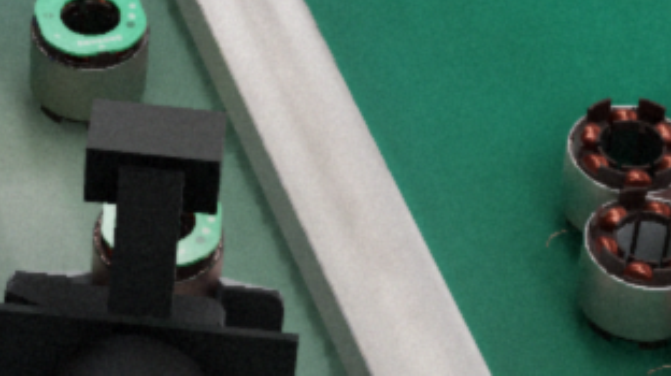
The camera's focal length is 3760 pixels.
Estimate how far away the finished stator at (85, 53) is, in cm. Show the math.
Physical span: about 4.4 cm
Opposite edges: (30, 53), (147, 53)
Apparent span = 147 - 30 = 117 px
Distance from the camera = focal length * physical span / apparent span = 3760 * 4.4 / 117 = 141.4 cm
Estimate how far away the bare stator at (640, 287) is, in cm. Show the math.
Physical span: about 5.2 cm
Opposite edges: (631, 341), (656, 197)
Apparent span = sqrt((656 - 631)^2 + (341 - 197)^2) = 146 px
Distance from the camera = focal length * physical span / apparent span = 3760 * 5.2 / 146 = 133.9 cm
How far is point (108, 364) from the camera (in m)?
1.176
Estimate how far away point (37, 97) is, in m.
1.432
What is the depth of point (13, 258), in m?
1.383
